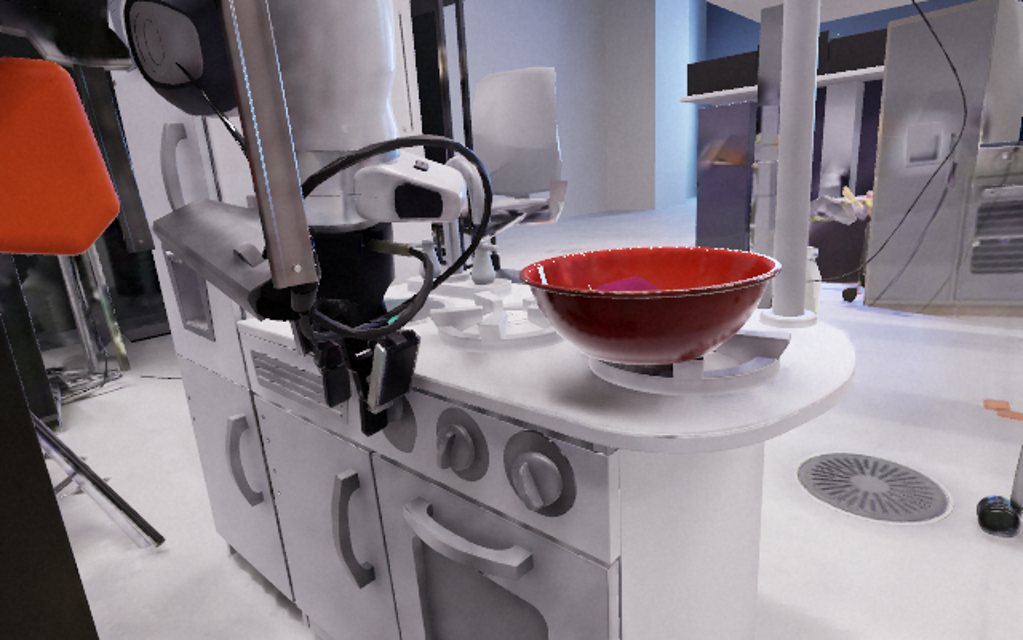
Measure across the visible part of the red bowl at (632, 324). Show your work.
Physical size ~ 12.3 cm
Edges: (537, 305), (757, 305)
Size in the image = 757 - 537 = 220 px
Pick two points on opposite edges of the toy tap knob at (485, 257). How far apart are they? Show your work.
Physical size ~ 5.1 cm
Edges: (482, 284), (487, 241)
Size in the image = sqrt((487 - 482)**2 + (284 - 241)**2) = 43 px
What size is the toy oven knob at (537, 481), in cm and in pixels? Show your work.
Physical size ~ 3.6 cm
Edges: (523, 452), (549, 504)
Size in the image = sqrt((549 - 523)**2 + (504 - 452)**2) = 58 px
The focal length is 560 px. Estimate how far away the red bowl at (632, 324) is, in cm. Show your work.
Distance from the camera = focal length * physical size / size in the image = 560 * 12.3 / 220 = 31.3 cm
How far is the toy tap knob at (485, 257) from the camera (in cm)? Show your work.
Distance from the camera = focal length * physical size / size in the image = 560 * 5.1 / 43 = 66.4 cm
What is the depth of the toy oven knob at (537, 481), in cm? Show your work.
Distance from the camera = focal length * physical size / size in the image = 560 * 3.6 / 58 = 34.8 cm
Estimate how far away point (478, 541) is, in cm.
42.6
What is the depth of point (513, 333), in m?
0.48
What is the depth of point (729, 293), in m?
0.29
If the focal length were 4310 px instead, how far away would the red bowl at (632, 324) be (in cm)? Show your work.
Distance from the camera = focal length * physical size / size in the image = 4310 * 12.3 / 220 = 241.0 cm
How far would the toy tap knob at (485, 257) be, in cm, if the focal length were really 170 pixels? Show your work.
Distance from the camera = focal length * physical size / size in the image = 170 * 5.1 / 43 = 20.2 cm
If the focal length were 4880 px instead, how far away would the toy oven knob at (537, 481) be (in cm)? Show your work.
Distance from the camera = focal length * physical size / size in the image = 4880 * 3.6 / 58 = 302.9 cm
